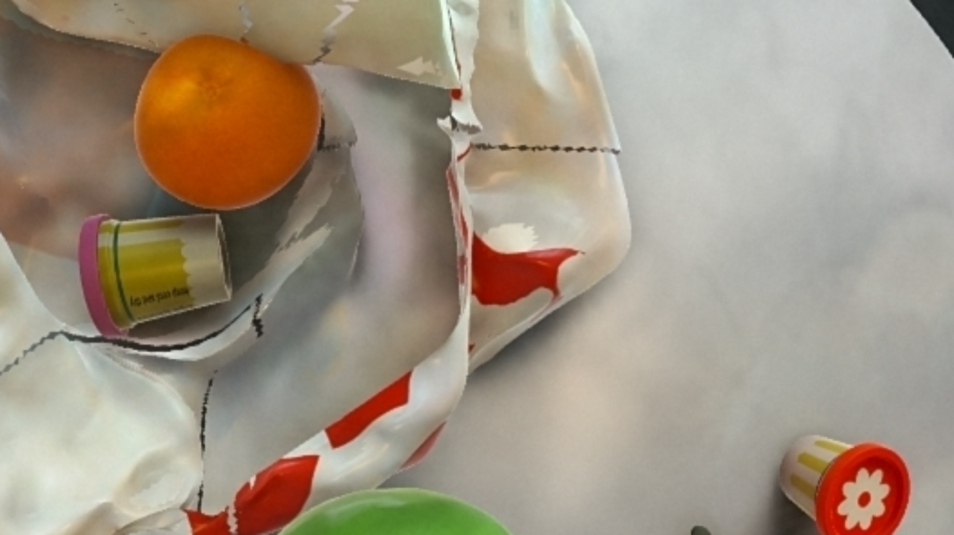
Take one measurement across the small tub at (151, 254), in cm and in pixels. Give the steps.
Actual size ≈ 4.0 cm
Edges: (154, 217), (172, 313)
Size in pixels = sqrt((172 - 154)^2 + (313 - 217)^2) = 98 px
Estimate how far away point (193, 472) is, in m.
0.256
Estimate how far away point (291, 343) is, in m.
0.306
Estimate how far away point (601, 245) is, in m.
0.282
